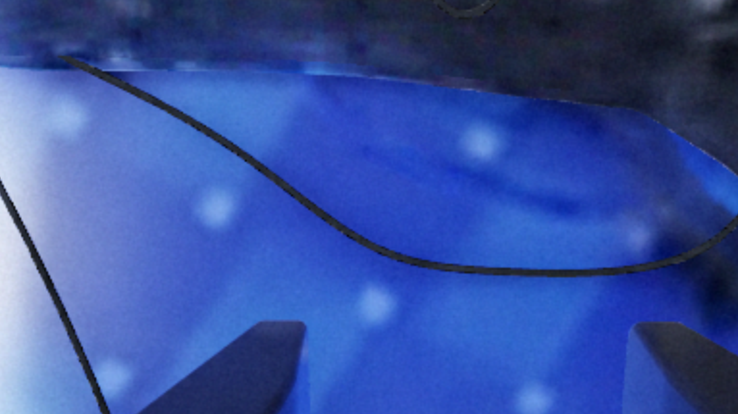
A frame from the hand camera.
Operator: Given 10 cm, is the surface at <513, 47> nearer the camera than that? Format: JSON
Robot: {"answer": false}
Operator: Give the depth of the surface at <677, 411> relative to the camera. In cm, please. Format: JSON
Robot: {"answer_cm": 9.0}
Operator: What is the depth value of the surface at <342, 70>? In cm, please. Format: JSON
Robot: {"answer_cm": 14.7}
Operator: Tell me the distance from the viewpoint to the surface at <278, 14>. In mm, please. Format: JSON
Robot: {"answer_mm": 145}
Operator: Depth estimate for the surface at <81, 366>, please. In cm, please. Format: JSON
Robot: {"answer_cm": 15.1}
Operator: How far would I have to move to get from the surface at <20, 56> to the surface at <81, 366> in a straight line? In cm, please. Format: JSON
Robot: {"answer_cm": 3.7}
